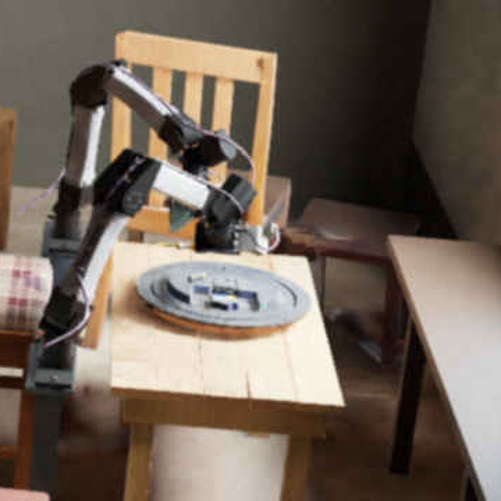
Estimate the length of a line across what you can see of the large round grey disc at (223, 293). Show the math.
Physical span ≈ 38.3 cm
Opposite edges: (137, 284), (308, 303)
Span in pixels = √((308 − 137)² + (303 − 284)²) = 172 px
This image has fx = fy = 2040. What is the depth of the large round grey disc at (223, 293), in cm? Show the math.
Depth = focal length × physical span / span in pixels = 2040 × 38.3 / 172 = 454.3 cm
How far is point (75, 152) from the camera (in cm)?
474.6
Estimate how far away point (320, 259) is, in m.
5.625
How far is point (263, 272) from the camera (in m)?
4.694
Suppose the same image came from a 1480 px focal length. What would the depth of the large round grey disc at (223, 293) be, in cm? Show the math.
Depth = focal length × physical span / span in pixels = 1480 × 38.3 / 172 = 329.6 cm
